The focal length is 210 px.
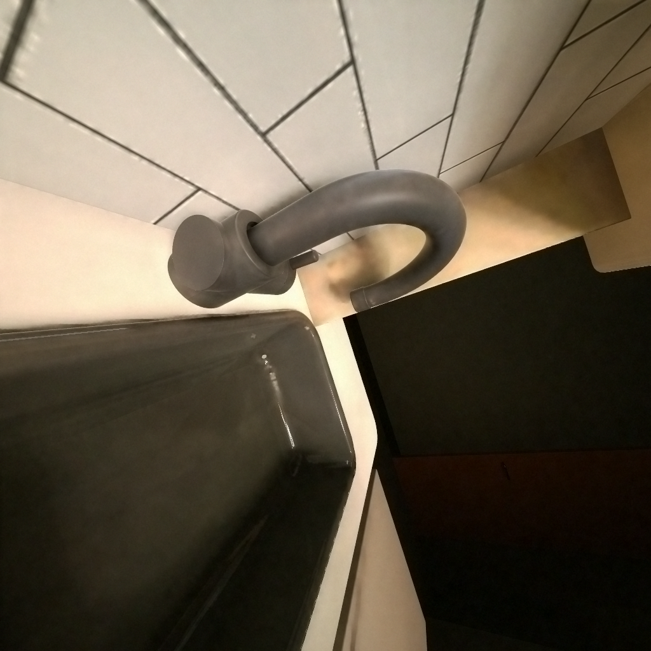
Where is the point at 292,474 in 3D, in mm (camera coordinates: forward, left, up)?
(212, 34, -154)

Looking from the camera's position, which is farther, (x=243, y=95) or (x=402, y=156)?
(x=402, y=156)

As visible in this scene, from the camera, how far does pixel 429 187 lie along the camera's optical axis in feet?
0.27

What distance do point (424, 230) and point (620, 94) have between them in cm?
14.6

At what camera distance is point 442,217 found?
0.09 metres

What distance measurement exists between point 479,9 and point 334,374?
9.68 inches

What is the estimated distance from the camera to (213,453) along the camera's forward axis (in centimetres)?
15.6

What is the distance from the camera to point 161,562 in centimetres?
11.5

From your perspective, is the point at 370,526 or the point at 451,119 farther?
the point at 370,526

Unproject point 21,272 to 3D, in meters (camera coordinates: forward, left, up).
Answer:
(0.065, 0.095, 0.017)

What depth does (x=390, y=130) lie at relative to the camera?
94mm

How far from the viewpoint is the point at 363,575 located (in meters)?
0.40

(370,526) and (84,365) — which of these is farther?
(370,526)

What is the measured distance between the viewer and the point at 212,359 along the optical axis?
0.539ft

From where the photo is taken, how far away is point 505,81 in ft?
0.29

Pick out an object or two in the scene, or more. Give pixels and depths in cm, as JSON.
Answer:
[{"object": "faucet", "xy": [206, 280], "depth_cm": 9.2}, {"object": "tap spout", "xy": [288, 231], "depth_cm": 8.8}]

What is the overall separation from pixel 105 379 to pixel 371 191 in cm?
14.0

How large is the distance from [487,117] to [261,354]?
0.771 feet
